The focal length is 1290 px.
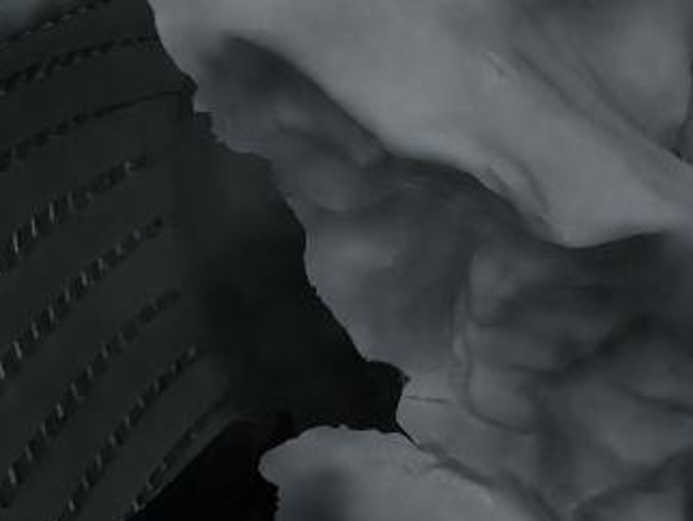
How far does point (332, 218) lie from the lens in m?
0.10

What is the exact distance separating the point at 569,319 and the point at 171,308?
0.348 feet

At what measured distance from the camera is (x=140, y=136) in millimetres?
182

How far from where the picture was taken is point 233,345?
0.21 meters

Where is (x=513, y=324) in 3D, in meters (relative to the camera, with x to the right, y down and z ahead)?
(0.013, 0.005, 0.101)

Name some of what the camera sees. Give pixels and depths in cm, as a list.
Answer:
- crumpled white tissue (595, 300): 9.6 cm

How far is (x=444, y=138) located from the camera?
71 mm

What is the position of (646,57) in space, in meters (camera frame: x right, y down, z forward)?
(0.021, -0.014, 0.089)

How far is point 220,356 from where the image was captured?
0.20 meters

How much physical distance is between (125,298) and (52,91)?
1.51 inches

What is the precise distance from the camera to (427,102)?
7.4 centimetres

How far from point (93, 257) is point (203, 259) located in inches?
1.08

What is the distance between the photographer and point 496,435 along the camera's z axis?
0.358 ft

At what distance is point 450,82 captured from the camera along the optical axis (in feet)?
0.24
